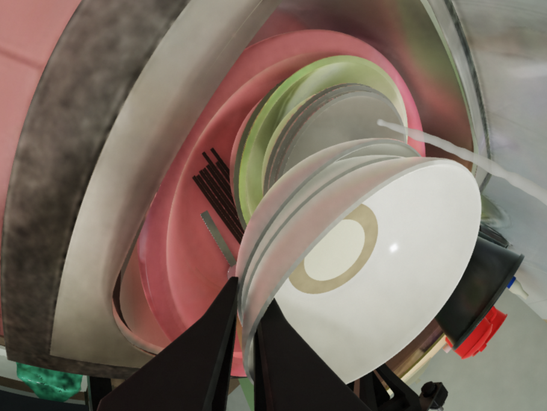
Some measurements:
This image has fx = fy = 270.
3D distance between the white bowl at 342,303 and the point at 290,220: 4 inches.
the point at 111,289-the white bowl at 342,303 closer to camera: The point at 111,289.
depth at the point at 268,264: 3 inches.
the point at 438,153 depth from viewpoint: 13 inches.
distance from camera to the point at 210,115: 6 inches.
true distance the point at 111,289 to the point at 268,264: 4 inches.
